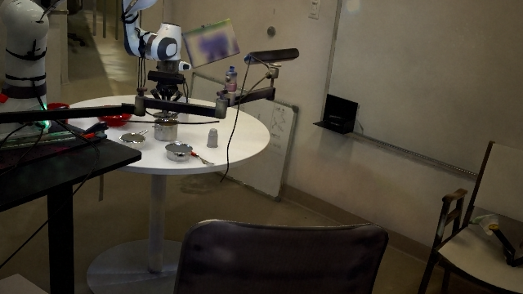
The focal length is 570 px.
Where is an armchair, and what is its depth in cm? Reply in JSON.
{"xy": [474, 261], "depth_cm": 228.9}
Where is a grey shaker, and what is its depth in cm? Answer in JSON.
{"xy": [213, 134], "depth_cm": 221.1}
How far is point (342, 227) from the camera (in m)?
0.993
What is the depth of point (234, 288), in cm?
108.7
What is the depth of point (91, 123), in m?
2.340
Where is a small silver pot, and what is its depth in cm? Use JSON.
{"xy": [182, 150], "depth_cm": 213.3}
